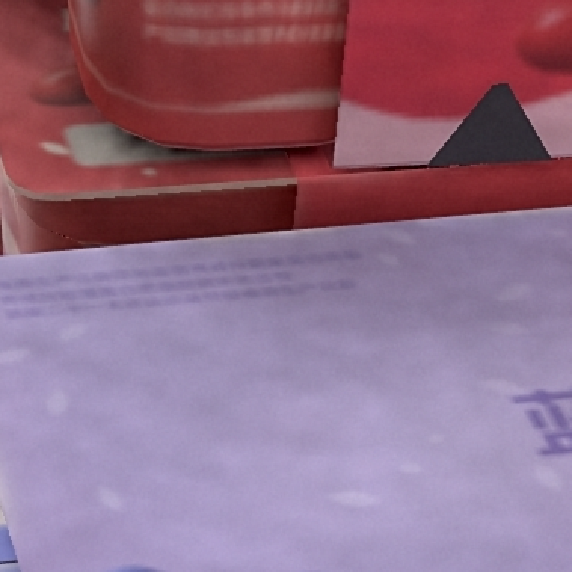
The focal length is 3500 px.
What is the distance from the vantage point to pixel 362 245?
465 mm

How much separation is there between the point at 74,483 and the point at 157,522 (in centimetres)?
1.2

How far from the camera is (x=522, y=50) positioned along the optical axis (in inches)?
18.44

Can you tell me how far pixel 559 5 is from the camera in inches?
18.30

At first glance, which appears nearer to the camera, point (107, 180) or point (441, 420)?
point (441, 420)

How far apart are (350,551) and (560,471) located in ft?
0.103

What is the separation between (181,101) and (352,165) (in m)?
0.025

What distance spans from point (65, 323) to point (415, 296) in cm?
4.6

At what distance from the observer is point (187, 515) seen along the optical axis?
0.410 meters

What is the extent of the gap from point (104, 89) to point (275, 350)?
0.175 feet

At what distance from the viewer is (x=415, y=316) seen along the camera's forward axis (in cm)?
45.0

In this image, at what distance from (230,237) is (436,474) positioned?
6.0 centimetres

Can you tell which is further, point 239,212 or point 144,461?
point 239,212

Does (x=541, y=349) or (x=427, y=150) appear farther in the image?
(x=427, y=150)

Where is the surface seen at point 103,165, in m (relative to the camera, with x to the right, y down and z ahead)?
(-0.025, -0.016, 0.476)

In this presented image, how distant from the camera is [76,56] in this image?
0.490 m

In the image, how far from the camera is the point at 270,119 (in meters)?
0.473

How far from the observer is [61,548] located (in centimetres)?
40.3

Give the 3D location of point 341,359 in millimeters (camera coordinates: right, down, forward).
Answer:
(7, 9, 441)

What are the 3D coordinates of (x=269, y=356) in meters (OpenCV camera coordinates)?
(-0.002, 0.009, 0.441)

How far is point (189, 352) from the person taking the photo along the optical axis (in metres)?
0.440
